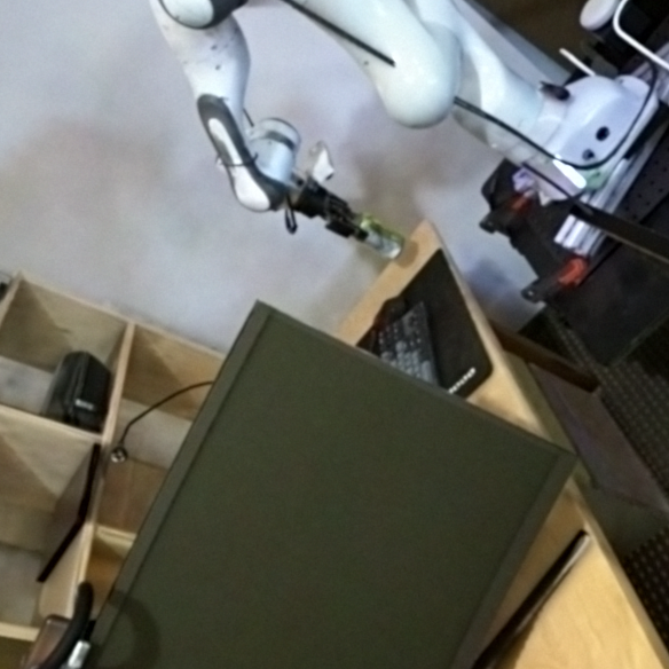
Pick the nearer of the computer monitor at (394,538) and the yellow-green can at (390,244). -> The computer monitor
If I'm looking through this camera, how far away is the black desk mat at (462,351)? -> About 1.204 metres
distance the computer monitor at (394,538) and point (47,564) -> About 0.767 metres
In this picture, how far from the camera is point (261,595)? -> About 0.675 metres
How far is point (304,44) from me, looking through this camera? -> About 1.572 metres
